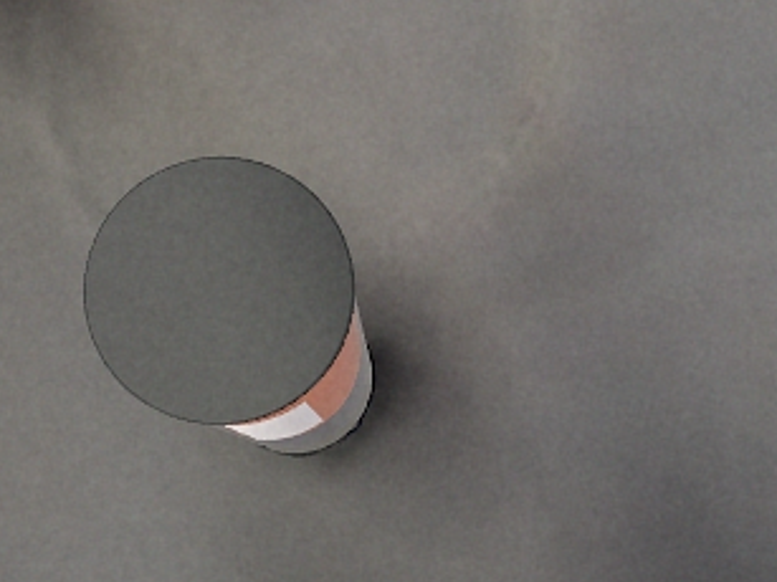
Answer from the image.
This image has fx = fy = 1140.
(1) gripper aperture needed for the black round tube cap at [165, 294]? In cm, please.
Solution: about 4.2 cm
